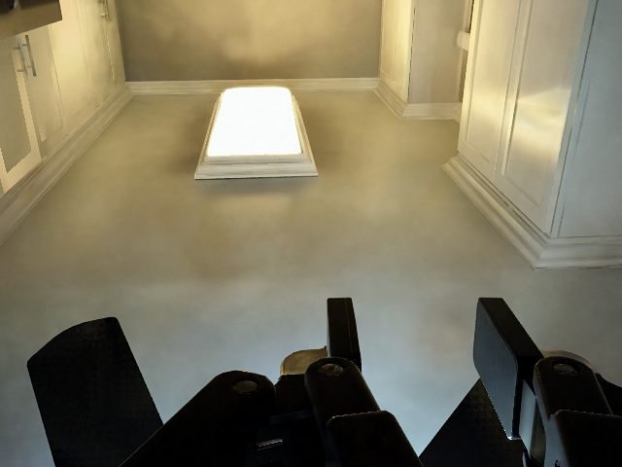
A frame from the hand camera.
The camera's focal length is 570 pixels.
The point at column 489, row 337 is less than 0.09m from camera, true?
nope
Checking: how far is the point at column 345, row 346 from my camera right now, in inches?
approximately 5.4in
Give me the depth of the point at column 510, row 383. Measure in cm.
approximately 13.5cm
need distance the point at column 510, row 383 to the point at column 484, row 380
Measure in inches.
approximately 0.9in
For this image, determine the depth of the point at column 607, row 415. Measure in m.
approximately 0.099m
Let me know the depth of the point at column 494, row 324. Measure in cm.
approximately 14.8cm
